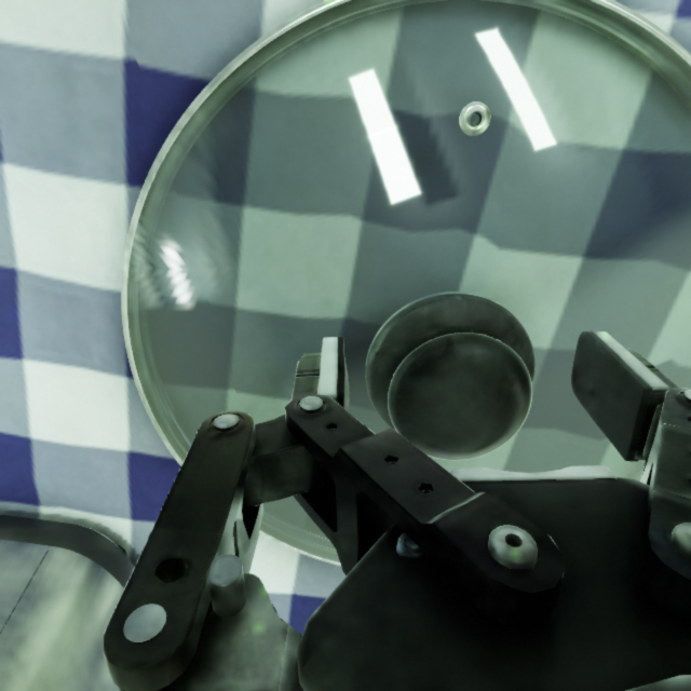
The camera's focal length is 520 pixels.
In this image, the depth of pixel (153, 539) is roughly 8.3 cm.
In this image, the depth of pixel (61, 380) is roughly 22.4 cm.
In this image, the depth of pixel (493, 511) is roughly 7.7 cm.
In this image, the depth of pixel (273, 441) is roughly 11.5 cm.
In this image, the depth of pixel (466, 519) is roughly 7.6 cm.
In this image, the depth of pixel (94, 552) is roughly 24.0 cm.
